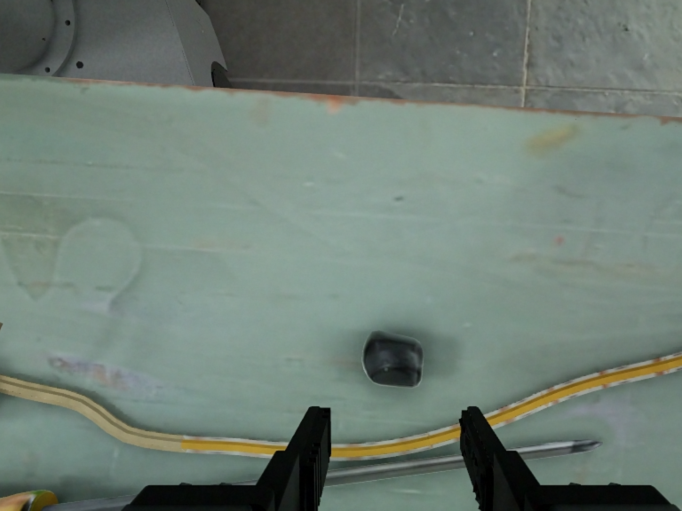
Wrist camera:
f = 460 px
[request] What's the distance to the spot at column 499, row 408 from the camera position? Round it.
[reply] 21 cm.
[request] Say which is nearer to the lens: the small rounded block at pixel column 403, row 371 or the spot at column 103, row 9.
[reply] The small rounded block at pixel column 403, row 371.
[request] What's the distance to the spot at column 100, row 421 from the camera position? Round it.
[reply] 22 cm.
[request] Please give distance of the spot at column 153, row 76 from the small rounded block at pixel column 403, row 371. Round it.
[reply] 81 cm.
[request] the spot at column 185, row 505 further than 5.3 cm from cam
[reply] Yes.
